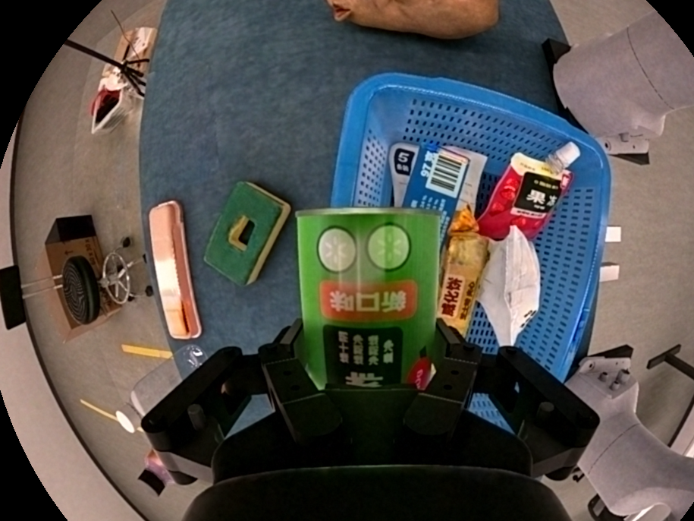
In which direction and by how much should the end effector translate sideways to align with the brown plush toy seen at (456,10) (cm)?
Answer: 8.6 cm to the right or so.
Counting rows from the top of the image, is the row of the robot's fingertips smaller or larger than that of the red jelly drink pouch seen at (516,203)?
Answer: The row number is larger for the robot's fingertips.
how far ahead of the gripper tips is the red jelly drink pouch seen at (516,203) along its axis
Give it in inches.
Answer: About 4.1 in.
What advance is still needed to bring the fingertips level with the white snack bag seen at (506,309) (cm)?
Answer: Approx. 4.8 cm.
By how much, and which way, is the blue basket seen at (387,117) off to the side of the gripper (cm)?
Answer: Looks like 1.7 cm to the right.
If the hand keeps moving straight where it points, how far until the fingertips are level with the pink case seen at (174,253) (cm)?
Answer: The pink case seen at (174,253) is 15.3 cm ahead.
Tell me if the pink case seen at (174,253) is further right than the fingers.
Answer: nope
